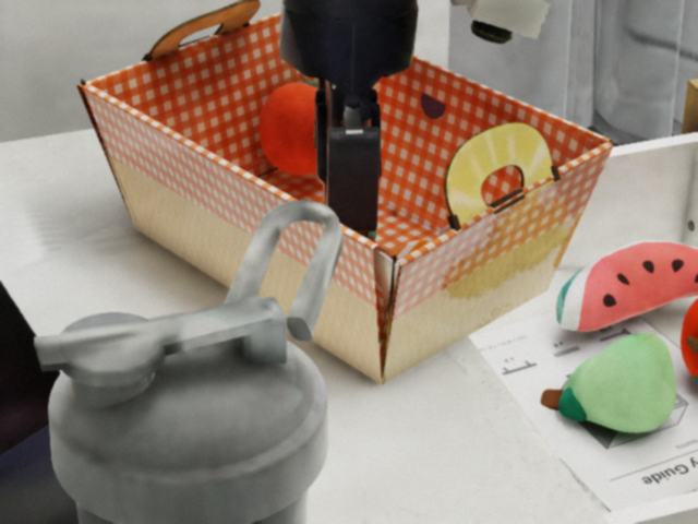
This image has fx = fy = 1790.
Input: Using depth, how far is the green fruit plush at <601, 393> from the watermelon at <591, 293>?
(A) 4.4 inches (B) 6.3 inches (C) 9.0 inches (D) 3.0 inches
Output: A
Input: How much depth separates the spot at pixel <279, 406> from the watermelon at <591, 293>?
(A) 17.2 inches (B) 25.5 inches
Output: B
Input: Looking from the camera, how much further away is the green fruit plush at <601, 393> than the spot at pixel <120, 409>?
(A) 3.9 inches (B) 6.9 inches (C) 12.4 inches (D) 22.2 inches
Output: D
Input: Between the spot at pixel <650, 205> and the spot at pixel <450, 20>, what's the distance?
(A) 34.8 inches (B) 60.8 inches
Output: B
